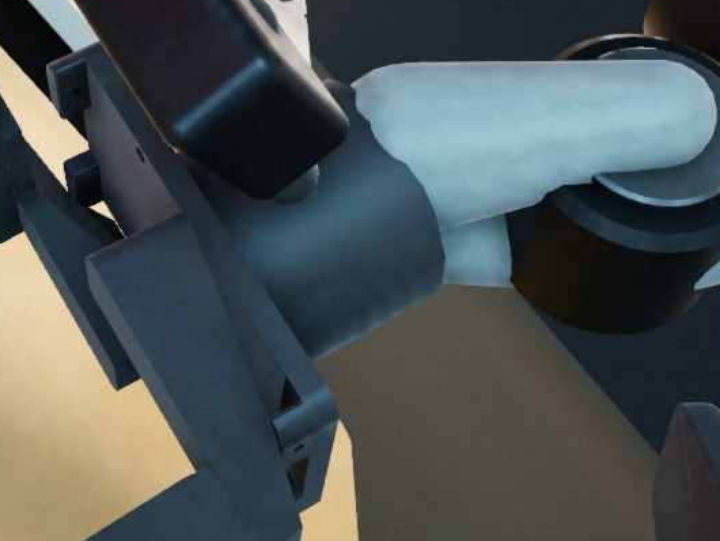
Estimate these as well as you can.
forward gap from the jaw tips along the gripper's axis to the spot at pixel (311, 305) - 12.4 cm
fingertips → the spot at pixel (113, 53) - 11.4 cm
lateral gap from the jaws to the spot at pixel (311, 305) - Right: 0.8 cm
